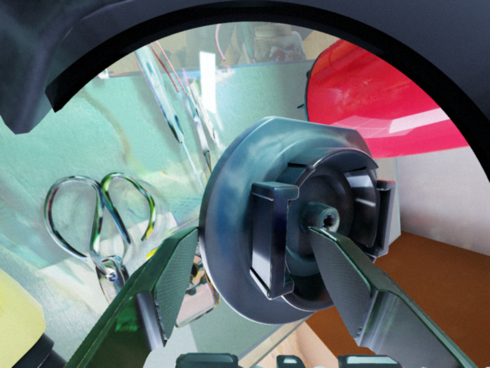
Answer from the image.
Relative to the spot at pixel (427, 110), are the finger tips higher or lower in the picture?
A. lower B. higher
A
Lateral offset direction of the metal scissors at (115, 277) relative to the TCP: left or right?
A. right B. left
B
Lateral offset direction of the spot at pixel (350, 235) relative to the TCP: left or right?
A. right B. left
A
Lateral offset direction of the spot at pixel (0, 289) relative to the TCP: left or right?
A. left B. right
A
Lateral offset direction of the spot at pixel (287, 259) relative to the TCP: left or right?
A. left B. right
B
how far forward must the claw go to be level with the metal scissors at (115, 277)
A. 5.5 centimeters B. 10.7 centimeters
A
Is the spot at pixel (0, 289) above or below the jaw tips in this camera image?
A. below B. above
A
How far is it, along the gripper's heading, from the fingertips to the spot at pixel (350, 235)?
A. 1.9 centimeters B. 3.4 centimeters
B
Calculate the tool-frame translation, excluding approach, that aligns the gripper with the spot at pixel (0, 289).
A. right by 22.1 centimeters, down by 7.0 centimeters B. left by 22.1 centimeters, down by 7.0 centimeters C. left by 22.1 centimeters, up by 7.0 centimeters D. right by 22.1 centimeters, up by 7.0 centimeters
B
